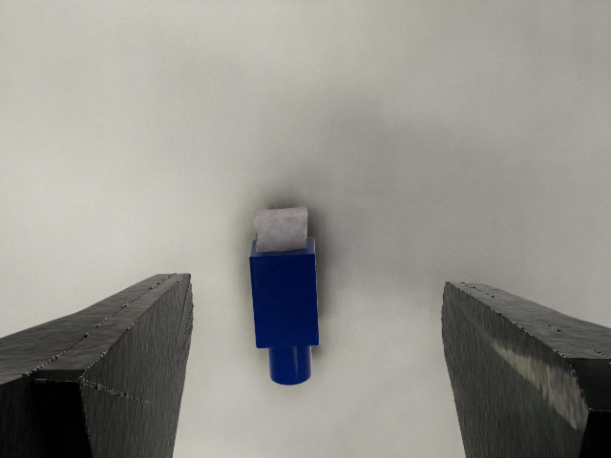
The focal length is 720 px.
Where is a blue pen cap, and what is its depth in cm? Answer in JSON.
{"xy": [276, 238], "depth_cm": 15.2}
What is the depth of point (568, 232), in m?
0.16
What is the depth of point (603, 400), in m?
0.06
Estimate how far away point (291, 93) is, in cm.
15.2
